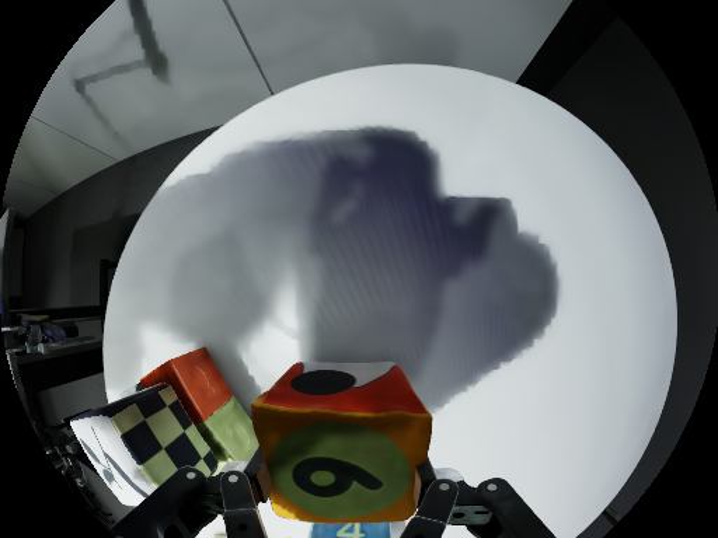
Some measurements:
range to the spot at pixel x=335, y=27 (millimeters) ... 508
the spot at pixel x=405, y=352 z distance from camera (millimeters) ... 190
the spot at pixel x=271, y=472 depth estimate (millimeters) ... 83
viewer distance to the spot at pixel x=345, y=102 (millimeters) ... 202
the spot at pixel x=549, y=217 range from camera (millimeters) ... 191
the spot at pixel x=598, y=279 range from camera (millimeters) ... 186
